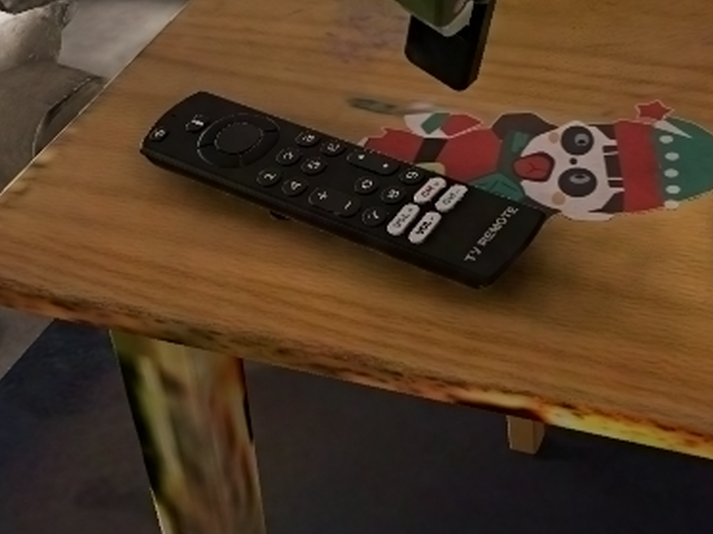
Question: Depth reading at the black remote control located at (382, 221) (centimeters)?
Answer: 48.0 cm

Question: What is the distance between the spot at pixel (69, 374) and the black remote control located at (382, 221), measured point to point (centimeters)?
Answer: 80.8 cm

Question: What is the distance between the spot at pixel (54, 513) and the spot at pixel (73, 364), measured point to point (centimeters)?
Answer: 16.6 cm

